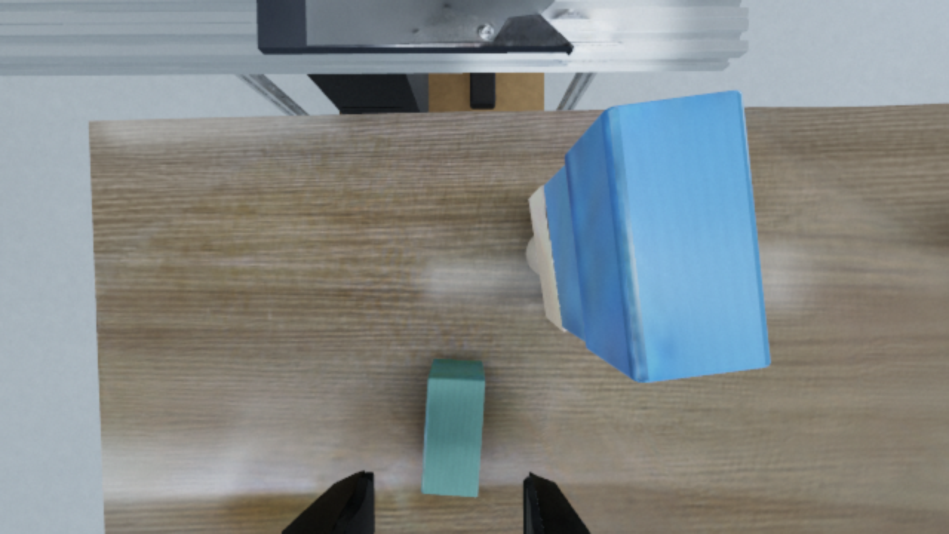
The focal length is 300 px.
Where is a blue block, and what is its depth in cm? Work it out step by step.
Location: (662, 220)
Edges: (650, 101), (682, 378)
Apparent span = sqrt((682 - 650)^2 + (378 - 101)^2) = 279 px
True span ≈ 5.9 cm
Distance = focal length * true span / apparent span = 300 * 5.9 / 279 = 6.3 cm
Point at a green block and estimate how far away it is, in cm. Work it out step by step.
Location: (448, 441)
Edges: (424, 425), (481, 429)
Apparent span = sqrt((481 - 424)^2 + (429 - 425)^2) = 57 px
True span ≈ 3.0 cm
Distance = focal length * true span / apparent span = 300 * 3.0 / 57 = 15.8 cm
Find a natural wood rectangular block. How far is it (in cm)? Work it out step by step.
Location: (546, 276)
Edges: (535, 191), (556, 326)
Apparent span = sqrt((556 - 535)^2 + (326 - 191)^2) = 137 px
True span ≈ 6.1 cm
Distance = focal length * true span / apparent span = 300 * 6.1 / 137 = 13.4 cm
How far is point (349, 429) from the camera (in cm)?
18.4
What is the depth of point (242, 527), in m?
0.186
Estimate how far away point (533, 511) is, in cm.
8.4
